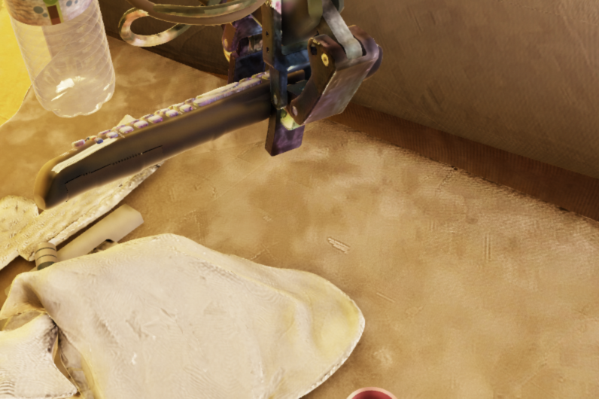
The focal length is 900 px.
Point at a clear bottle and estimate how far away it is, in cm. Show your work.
Location: (69, 47)
Edges: (18, 45), (103, 25)
Size in pixels = sqrt((103 - 18)**2 + (45 - 25)**2) = 87 px
Physical size ~ 6.1 cm
Depth = focal length * physical size / size in pixels = 900 * 6.1 / 87 = 63.1 cm
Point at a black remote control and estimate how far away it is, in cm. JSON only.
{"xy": [211, 116], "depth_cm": 47.9}
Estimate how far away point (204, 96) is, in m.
0.492
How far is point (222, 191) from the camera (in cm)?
62.8
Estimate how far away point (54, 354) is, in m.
0.497
